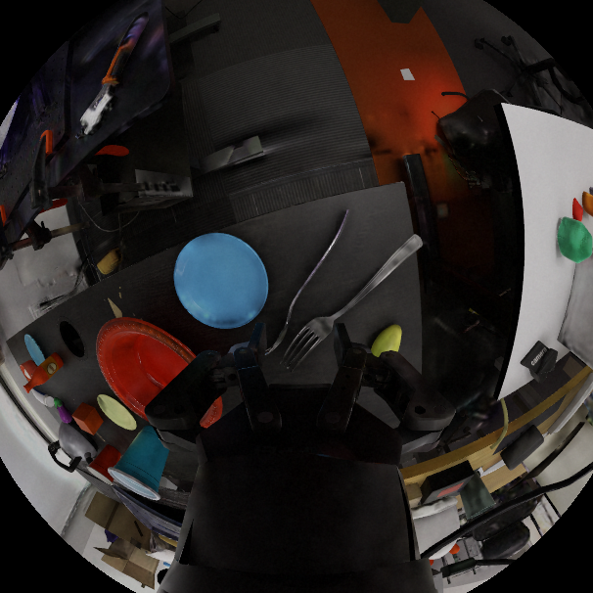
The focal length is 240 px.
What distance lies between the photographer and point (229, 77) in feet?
2.211

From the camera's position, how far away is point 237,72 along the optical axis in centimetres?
66.5

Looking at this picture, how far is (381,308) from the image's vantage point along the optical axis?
0.237m

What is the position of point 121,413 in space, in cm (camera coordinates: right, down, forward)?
(-33.5, 22.5, 32.9)

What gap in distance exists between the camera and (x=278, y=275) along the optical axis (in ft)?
0.743

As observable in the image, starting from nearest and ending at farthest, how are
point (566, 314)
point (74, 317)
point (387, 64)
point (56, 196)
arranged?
point (56, 196) < point (74, 317) < point (566, 314) < point (387, 64)

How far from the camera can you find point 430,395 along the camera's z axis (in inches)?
3.60

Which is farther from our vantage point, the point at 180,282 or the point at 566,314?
the point at 566,314

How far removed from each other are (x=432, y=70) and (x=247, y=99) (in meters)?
0.874

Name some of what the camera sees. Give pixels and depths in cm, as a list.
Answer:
- silver utensil (342, 226): 19.2 cm
- blue cup (147, 450): 28.4 cm
- blue plate (215, 261): 21.9 cm

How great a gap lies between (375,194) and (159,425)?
0.755ft

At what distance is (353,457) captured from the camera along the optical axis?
0.226 feet

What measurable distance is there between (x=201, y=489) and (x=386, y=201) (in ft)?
0.766

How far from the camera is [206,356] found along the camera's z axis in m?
0.127

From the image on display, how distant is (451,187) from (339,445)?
3.777 feet

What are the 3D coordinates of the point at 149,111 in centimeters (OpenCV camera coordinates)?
(-15.1, -18.6, 15.4)

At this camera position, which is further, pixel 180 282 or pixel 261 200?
pixel 261 200

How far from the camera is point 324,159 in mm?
821
